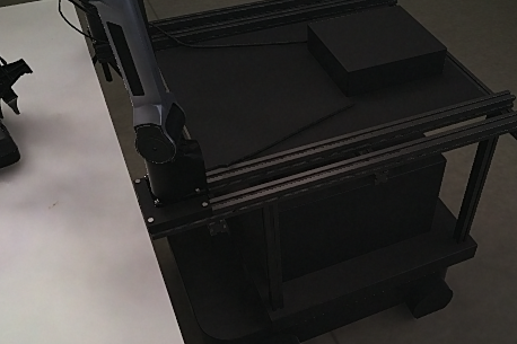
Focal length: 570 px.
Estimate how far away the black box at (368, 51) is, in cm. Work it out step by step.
Actual size ~ 28.4 cm
Endpoints: (318, 62), (435, 37)
Apparent size = sqrt((435 - 318)**2 + (62 - 37)**2) = 120 px
Depth = focal length * actual size / apparent size = 570 * 28.4 / 120 = 134.9 cm
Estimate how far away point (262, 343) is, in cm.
153.5
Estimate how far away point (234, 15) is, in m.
1.514
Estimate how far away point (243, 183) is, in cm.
109.2
